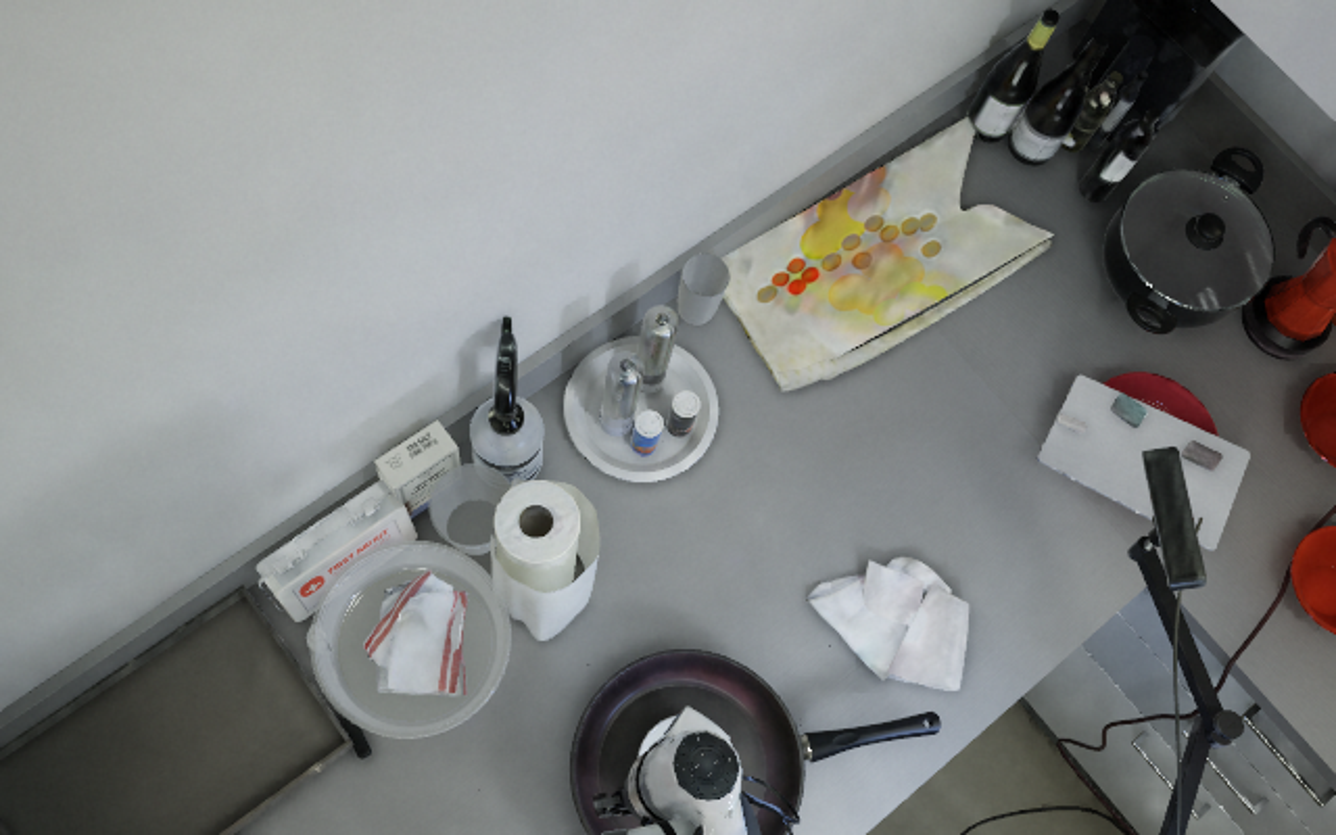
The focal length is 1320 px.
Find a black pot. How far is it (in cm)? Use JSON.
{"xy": [1147, 307], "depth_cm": 199.4}
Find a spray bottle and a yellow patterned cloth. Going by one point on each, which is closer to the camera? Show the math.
Spray bottle: at (510, 422), depth: about 174.1 cm
Yellow patterned cloth: at (925, 241), depth: about 210.4 cm
Compare the depths: 174.1 < 210.4
Closer: spray bottle
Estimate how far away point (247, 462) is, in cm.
152.2
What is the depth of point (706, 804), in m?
1.313
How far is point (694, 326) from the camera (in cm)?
202.6
